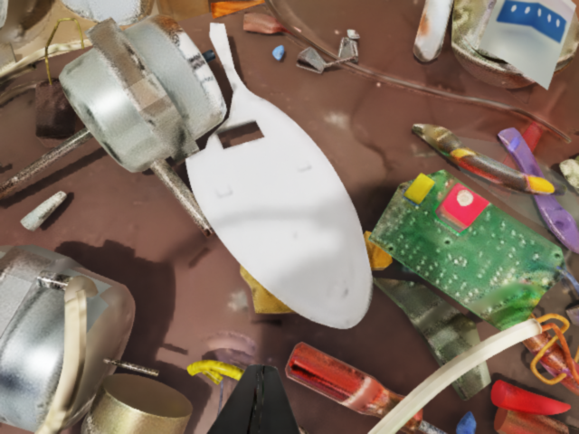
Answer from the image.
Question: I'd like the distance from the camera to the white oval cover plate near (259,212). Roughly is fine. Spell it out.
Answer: twenty-six centimetres

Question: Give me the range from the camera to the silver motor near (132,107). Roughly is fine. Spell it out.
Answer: twenty-three centimetres

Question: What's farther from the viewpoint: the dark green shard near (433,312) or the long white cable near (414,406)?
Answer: the dark green shard

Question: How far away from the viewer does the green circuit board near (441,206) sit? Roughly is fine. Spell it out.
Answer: twenty-six centimetres

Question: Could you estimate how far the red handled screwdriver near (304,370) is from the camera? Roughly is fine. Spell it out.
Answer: twenty-three centimetres

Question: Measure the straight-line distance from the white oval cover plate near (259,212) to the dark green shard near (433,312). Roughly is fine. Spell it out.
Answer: fourteen centimetres

